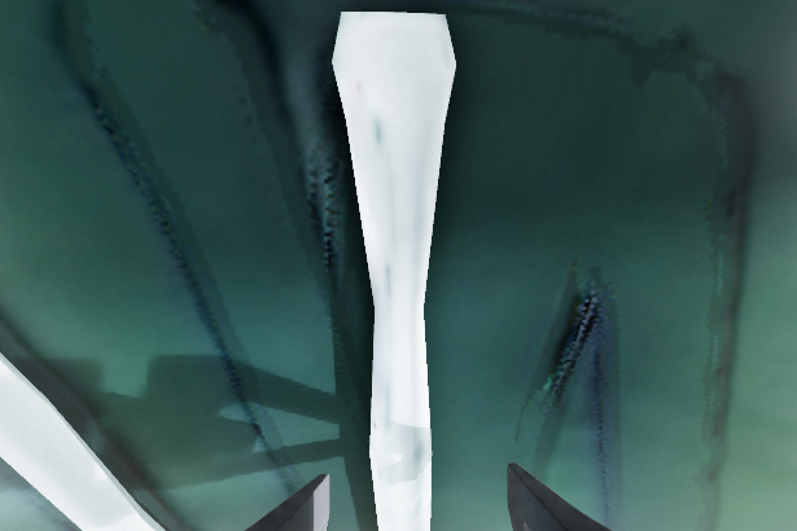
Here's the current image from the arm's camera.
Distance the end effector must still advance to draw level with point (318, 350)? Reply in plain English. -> I'd say 1.0 centimeters.
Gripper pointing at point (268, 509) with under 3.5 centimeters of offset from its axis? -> No.
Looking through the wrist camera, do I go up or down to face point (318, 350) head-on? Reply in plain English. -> Go up to aim at point (318, 350).
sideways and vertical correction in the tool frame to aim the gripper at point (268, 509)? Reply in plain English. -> To center point (268, 509) on the tool axis, the gripper moves 7.0 centimeters to the left and 4.5 centimeters down.
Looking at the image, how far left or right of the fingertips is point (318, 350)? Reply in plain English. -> 3.6 centimeters to the left or so.
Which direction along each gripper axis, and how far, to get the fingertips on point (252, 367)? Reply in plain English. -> Go 6.1 centimeters to the left, 3.4 centimeters up and 1.2 centimeters forward.
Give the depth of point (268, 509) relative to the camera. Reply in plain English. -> 13.4 centimeters.
